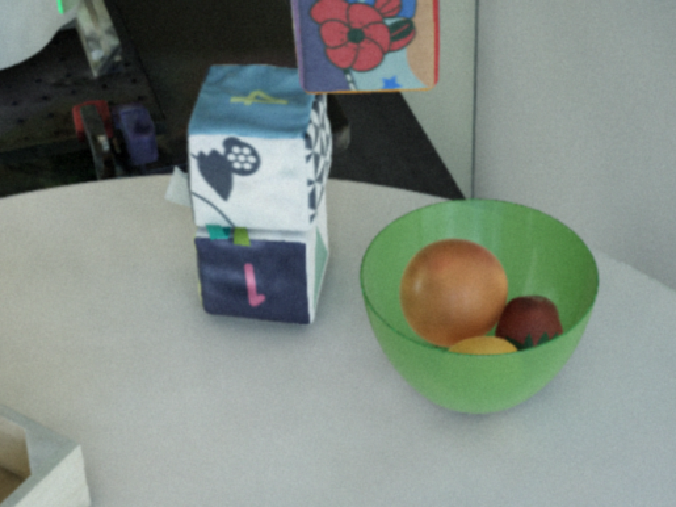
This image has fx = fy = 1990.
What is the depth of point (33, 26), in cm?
166.4
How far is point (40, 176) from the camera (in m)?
1.60
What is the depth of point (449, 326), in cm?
128.8
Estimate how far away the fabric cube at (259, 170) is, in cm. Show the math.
True size ≈ 10.9 cm
Endpoints: (257, 64), (261, 229)
Size in pixels = √((261 - 257)² + (229 - 64)²) = 165 px
Distance = focal length × true size / size in pixels = 1990 × 10.9 / 165 = 131.5 cm
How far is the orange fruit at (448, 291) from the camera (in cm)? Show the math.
True size ≈ 7.2 cm
Endpoints: (401, 309), (505, 271)
Size in pixels = √((505 - 401)² + (309 - 271)²) = 111 px
Distance = focal length × true size / size in pixels = 1990 × 7.2 / 111 = 129.1 cm
